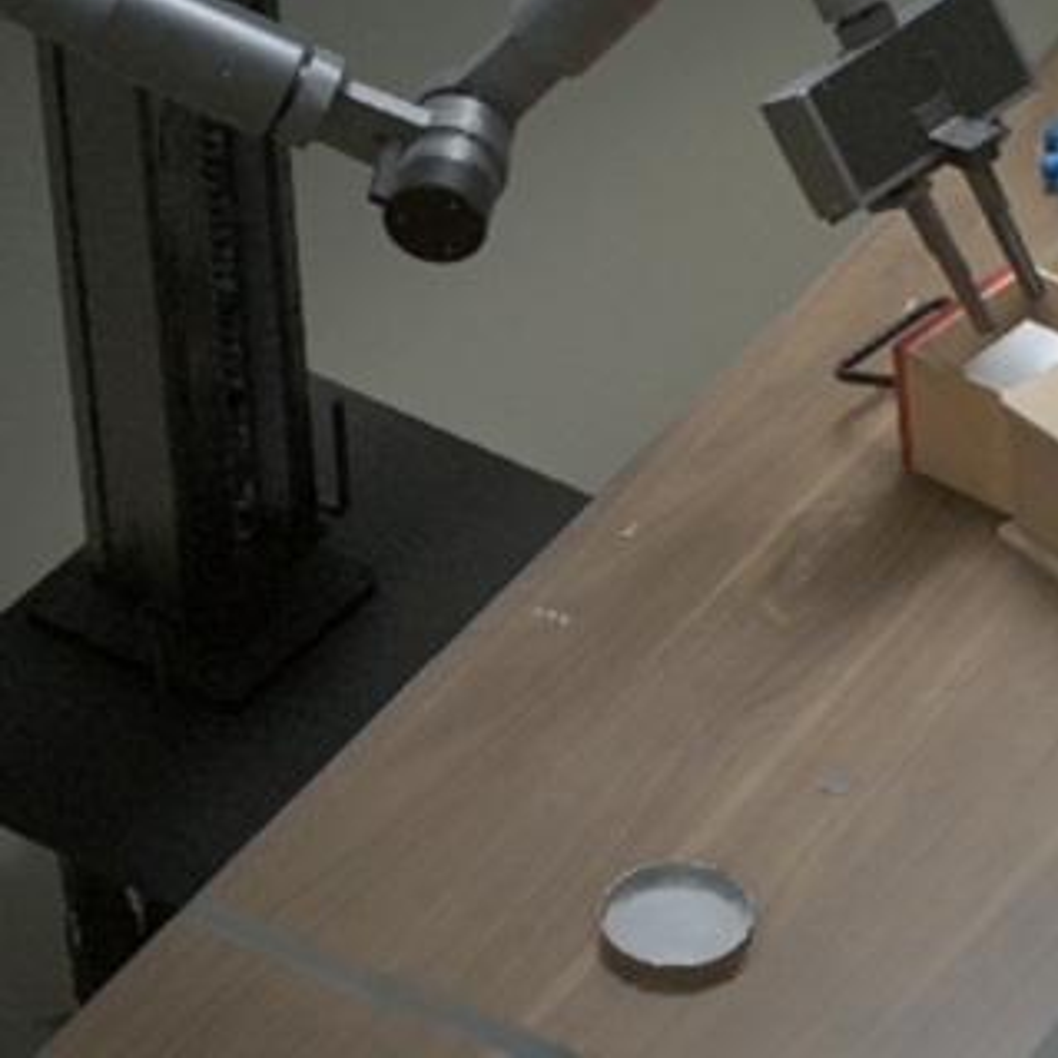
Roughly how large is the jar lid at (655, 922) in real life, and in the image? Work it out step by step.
Physical span ≈ 8.8 cm
Edge pixels: (596, 922), (752, 922)
Span in pixels = 752 - 596 = 156 px
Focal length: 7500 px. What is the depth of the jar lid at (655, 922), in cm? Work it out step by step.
Depth = focal length × physical span / span in pixels = 7500 × 8.8 / 156 = 423.1 cm
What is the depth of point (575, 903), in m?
4.239
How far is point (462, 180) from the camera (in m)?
4.408
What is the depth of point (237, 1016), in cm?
416.7
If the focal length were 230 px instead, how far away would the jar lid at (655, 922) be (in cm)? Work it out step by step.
Depth = focal length × physical span / span in pixels = 230 × 8.8 / 156 = 13.0 cm
